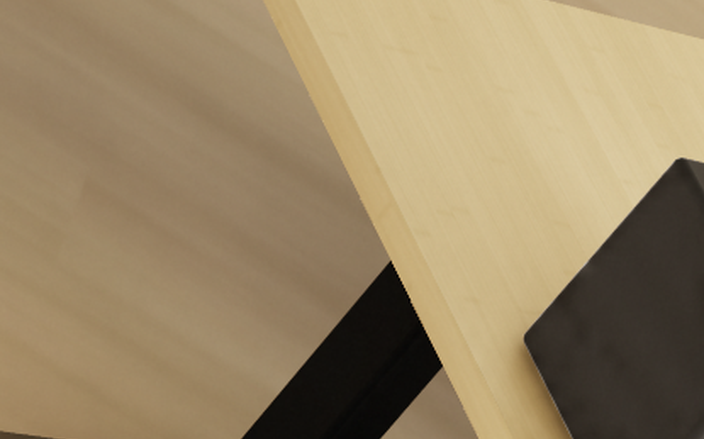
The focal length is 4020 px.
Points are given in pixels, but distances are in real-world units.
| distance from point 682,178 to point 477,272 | 0.22 meters |
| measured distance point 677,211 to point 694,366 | 0.12 meters |
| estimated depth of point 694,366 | 2.92 meters |
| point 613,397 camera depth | 2.98 meters |
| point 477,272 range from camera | 3.11 meters |
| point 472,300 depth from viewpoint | 3.07 meters |
